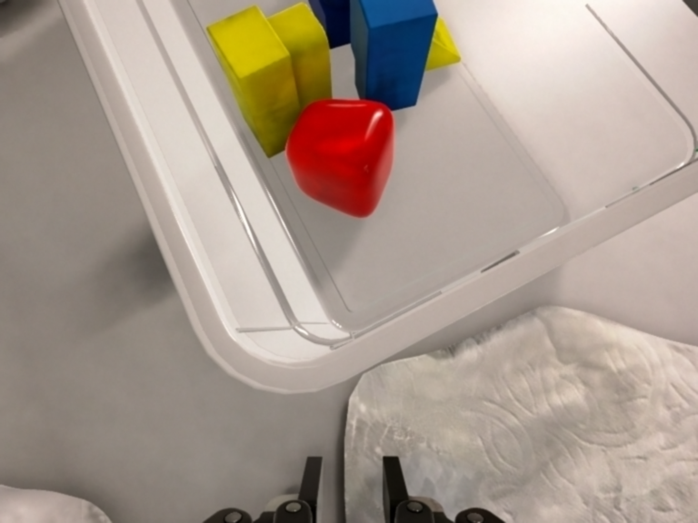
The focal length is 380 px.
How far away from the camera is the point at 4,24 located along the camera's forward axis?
0.246 meters

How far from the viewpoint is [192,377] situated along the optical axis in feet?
0.622

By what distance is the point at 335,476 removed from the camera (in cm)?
17.8

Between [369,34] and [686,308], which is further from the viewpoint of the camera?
[686,308]

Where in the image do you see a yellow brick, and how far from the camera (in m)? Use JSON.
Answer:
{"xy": [264, 64], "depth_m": 0.157}

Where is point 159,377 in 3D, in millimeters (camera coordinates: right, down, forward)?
(-94, 57, 190)

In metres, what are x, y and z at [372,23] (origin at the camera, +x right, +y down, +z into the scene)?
(0.010, -0.102, 0.163)

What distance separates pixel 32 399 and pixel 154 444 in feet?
0.215

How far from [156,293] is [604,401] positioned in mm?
227

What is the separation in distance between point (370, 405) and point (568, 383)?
0.311 ft

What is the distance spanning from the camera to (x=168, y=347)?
19.3cm

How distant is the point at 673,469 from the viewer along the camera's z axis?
172mm

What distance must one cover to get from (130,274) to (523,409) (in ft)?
0.683

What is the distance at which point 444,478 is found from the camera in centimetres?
17.4

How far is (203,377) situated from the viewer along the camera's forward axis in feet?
0.622

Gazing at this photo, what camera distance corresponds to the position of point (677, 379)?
0.589 feet

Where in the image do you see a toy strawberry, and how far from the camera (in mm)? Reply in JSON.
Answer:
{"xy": [352, 162], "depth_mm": 160}

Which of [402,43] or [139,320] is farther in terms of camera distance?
[139,320]
